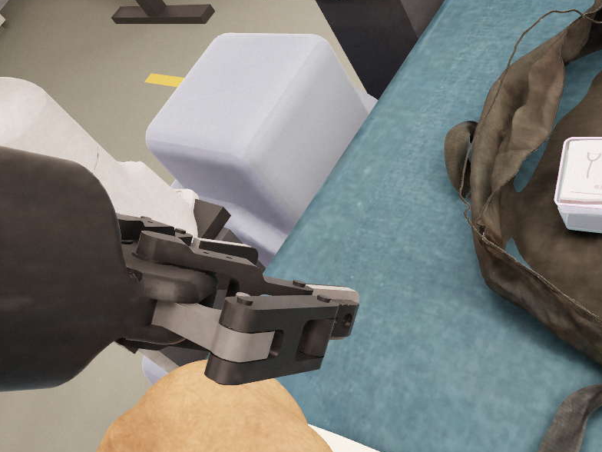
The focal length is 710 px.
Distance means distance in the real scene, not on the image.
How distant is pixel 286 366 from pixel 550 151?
1.411ft

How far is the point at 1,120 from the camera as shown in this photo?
56.4 cm

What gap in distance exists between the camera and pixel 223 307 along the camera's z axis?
0.698 feet

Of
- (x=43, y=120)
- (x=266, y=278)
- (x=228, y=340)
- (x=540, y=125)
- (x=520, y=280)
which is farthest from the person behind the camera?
(x=43, y=120)

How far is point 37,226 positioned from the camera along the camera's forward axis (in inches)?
7.63

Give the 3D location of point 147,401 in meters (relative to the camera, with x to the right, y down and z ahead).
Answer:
(-0.097, 0.111, 0.451)

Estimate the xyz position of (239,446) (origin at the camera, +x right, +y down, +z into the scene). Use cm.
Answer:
(-3.3, 12.1, 38.9)

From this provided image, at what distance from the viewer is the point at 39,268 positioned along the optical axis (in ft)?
0.63

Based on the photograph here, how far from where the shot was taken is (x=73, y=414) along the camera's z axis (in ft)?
5.97

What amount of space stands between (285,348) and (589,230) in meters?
0.36

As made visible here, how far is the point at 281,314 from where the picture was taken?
22.3cm

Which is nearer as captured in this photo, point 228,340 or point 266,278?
point 228,340

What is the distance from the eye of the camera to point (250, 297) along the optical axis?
225 mm

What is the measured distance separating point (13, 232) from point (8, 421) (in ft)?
6.39

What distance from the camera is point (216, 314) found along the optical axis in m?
0.22

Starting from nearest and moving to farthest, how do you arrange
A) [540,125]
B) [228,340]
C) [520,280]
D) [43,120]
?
[228,340]
[520,280]
[540,125]
[43,120]

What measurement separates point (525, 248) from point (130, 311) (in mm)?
398

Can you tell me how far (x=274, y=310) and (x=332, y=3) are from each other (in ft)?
2.58

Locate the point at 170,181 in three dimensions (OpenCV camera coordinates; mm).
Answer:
(-409, -140, 2230)

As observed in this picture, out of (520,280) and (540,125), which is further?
(540,125)

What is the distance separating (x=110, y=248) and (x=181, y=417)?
24.2cm

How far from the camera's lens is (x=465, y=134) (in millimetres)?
596
